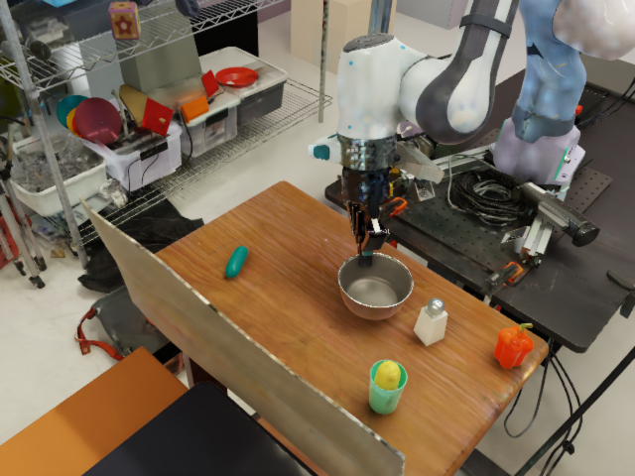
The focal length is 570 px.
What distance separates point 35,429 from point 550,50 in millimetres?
1113

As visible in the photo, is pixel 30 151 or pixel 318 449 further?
pixel 30 151

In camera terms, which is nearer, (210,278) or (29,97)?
(210,278)

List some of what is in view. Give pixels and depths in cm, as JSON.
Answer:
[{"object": "white salt shaker", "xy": [432, 327], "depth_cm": 84.7}, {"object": "coiled cable", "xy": [500, 191], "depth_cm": 121.2}, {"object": "cardboard panel", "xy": [149, 283], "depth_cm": 86.9}, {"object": "silver metal bowl", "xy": [388, 276], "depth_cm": 94.7}]

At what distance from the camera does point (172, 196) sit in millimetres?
2325

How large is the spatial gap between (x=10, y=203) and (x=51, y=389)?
2.266 ft

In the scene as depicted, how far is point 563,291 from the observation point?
3.399 feet

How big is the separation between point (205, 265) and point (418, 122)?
17.45 inches

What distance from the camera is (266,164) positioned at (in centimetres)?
252.0

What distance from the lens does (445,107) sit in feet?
2.354

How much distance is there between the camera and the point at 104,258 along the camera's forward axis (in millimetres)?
2016

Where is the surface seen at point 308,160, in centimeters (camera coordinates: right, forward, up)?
(-4.2, 255.5, 35.0)

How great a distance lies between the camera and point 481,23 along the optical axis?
0.699 m

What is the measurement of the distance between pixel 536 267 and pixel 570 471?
792mm

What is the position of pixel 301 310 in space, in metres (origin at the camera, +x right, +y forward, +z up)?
(-0.026, 0.916, -0.118)

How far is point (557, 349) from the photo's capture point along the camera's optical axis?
172.9cm

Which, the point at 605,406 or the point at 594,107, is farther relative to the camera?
the point at 605,406

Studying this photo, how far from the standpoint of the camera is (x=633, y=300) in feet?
3.374
